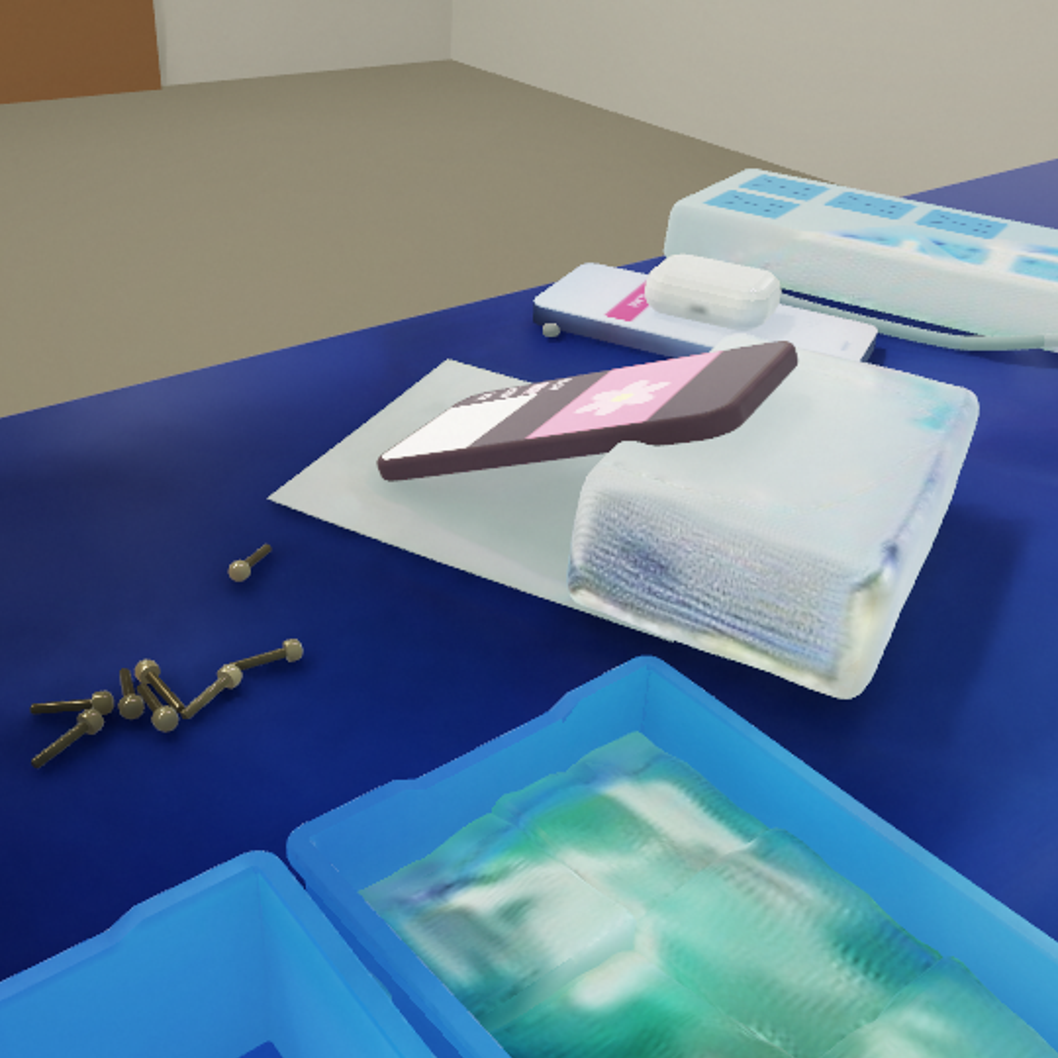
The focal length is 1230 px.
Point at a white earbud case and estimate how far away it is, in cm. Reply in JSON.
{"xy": [704, 300], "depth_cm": 54.2}
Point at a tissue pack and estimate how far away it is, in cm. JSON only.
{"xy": [790, 516], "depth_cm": 34.0}
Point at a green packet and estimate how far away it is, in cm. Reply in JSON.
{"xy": [629, 833], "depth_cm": 24.9}
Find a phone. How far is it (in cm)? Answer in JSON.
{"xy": [696, 402], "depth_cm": 36.5}
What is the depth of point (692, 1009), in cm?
21.5
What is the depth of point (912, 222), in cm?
64.3
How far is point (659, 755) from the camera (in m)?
0.271
